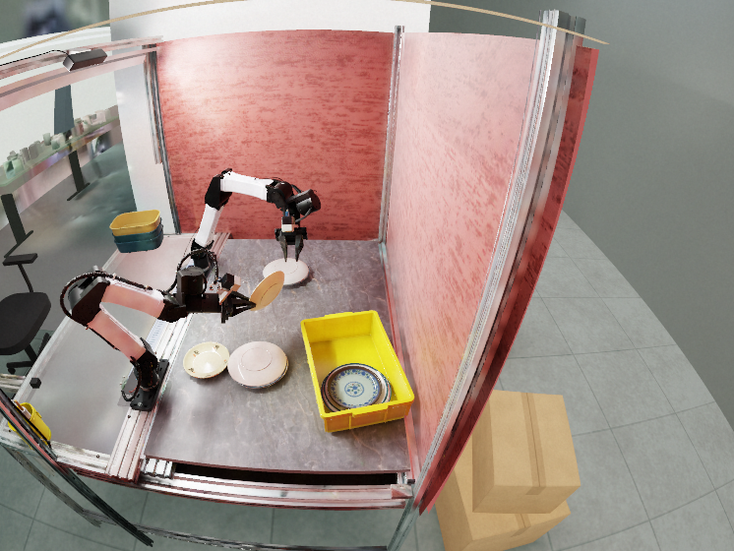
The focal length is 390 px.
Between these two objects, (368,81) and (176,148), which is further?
(176,148)

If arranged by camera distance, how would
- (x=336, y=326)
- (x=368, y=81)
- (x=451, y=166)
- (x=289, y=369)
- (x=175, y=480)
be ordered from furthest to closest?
(x=368, y=81) → (x=336, y=326) → (x=289, y=369) → (x=175, y=480) → (x=451, y=166)

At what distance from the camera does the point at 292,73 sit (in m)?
1.35

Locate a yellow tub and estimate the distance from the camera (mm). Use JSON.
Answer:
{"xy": [148, 220], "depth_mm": 1644}

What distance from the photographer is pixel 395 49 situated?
129.5 cm

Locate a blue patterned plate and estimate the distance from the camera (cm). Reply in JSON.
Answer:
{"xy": [340, 388], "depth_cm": 104.7}

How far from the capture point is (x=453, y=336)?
70.1 centimetres

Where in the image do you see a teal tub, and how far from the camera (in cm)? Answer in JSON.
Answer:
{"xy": [121, 246], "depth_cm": 153.0}

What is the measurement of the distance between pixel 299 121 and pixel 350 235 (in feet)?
1.93

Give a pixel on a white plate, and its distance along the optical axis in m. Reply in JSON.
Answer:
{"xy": [246, 358], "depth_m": 1.088}

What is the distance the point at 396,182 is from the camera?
4.793 ft

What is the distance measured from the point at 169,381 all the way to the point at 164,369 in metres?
0.04

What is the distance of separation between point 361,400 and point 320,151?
1.03 metres

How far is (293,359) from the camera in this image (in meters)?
1.15

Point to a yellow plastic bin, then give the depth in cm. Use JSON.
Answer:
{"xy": [355, 338], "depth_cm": 123.6}

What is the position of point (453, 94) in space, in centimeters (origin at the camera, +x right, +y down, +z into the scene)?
(16.2, -34.0, 66.1)

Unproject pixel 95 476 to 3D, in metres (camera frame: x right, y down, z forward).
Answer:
(-0.746, 0.552, 0.776)

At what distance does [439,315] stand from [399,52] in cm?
106.4

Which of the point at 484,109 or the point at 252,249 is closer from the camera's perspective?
the point at 484,109

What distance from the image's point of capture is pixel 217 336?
120.4cm

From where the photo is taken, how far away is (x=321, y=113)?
1.46 m

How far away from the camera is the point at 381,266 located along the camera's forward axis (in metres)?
1.60
